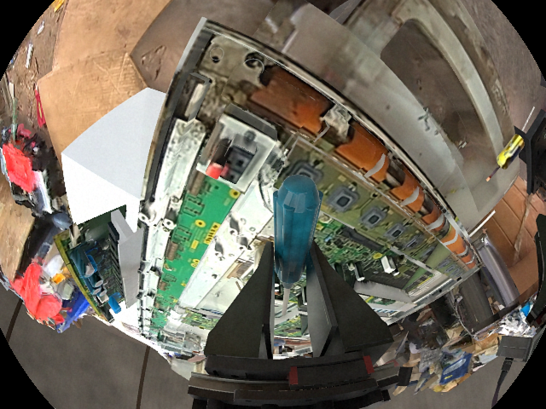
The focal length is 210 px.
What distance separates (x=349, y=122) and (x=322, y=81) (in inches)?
1.50

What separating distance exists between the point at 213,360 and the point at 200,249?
16.5cm

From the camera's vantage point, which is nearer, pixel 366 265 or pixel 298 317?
pixel 366 265

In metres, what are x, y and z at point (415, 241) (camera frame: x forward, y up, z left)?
(0.193, -0.042, -0.163)

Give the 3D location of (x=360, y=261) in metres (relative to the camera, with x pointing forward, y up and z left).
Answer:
(0.226, -0.068, -0.105)

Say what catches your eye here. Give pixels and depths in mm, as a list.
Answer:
- green circuit board (100, 277): 161 mm
- blue handled screwdriver (292, 258): 115 mm

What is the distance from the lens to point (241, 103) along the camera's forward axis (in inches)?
4.30

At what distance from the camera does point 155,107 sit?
29.5cm

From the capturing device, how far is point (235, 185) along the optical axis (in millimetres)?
138

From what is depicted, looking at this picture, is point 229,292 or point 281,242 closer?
point 281,242

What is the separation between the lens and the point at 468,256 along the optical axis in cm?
22.9

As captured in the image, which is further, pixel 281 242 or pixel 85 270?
pixel 85 270

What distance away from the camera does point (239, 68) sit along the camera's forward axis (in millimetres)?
93

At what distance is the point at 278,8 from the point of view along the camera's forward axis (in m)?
0.094

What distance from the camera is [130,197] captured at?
0.161 meters

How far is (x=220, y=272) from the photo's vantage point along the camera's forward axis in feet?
0.837

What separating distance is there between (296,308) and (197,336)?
0.430 m

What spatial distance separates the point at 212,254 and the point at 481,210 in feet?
1.462
